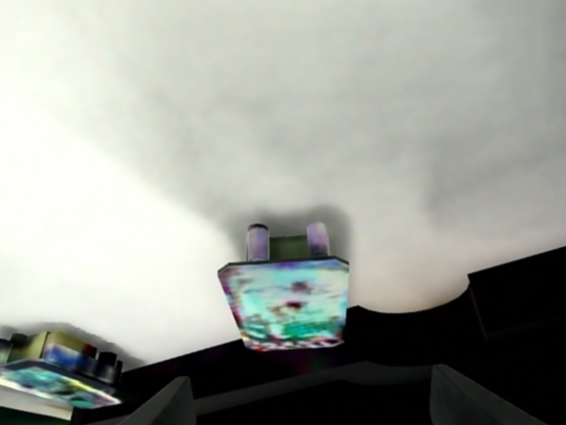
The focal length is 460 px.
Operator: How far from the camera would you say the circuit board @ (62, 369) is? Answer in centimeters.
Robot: ~19.1 centimeters
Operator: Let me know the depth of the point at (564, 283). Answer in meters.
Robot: ~0.153 meters
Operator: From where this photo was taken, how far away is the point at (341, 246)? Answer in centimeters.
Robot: ~15.5 centimeters
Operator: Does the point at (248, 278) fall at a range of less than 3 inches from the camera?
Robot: no
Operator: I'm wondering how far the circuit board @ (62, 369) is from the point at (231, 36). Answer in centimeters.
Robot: ~16.3 centimeters
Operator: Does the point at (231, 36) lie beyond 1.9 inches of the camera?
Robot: yes
